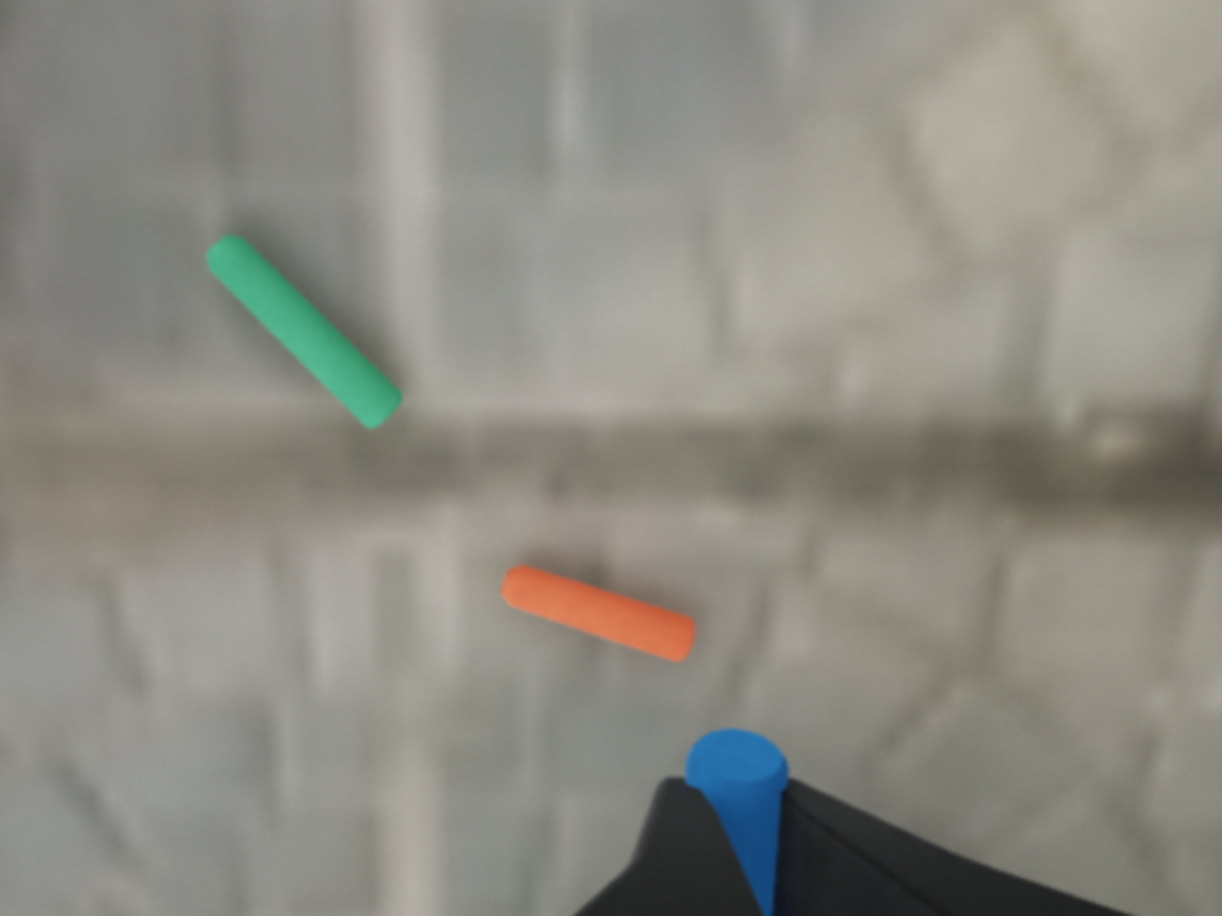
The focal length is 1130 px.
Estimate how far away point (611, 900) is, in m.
0.068
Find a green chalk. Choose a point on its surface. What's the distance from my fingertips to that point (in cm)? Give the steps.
Where the fingertips would meet: at (725, 836), depth ≈ 11.3 cm
Green chalk: at (304, 321), depth ≈ 20.8 cm
Forward = object depth − fingertip depth = 20.8 − 11.3 = 9.5 cm
Right of the fingertips ≈ -6.2 cm
Down from the fingertips ≈ -5.8 cm
Straight-line distance = √(forward² + right² + down²) = √(9.5² + (-6.2)² + (-5.8)²) = 12.7 cm
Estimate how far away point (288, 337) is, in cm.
20.8
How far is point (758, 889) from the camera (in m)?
0.105
